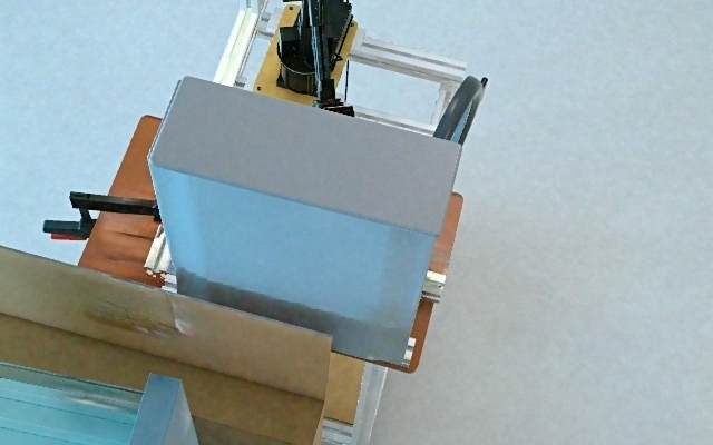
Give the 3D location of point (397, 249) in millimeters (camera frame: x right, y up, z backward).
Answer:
(53, -36, -1394)

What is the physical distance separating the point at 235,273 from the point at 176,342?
294 mm

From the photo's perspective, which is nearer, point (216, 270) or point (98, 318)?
point (216, 270)

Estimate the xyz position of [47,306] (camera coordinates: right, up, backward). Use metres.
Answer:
(-0.530, -0.144, -1.827)

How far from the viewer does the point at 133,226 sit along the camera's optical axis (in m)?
1.850

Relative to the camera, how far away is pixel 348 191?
135.0 centimetres

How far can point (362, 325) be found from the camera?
164.0cm

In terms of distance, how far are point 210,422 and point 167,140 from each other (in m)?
0.669

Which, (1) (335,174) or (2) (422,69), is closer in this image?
(1) (335,174)

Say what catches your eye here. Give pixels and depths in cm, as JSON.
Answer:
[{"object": "washing machine door", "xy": [453, 118], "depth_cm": 158.2}]

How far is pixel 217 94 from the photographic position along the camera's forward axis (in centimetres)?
140.6

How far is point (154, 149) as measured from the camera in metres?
1.363

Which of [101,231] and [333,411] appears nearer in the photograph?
[101,231]

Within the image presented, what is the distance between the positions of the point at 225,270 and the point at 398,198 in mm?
356

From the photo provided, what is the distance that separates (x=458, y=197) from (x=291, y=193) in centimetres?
62.7

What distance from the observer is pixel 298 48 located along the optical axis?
1.833 meters

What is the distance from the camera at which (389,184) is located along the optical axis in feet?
4.455

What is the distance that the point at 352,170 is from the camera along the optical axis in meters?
1.364
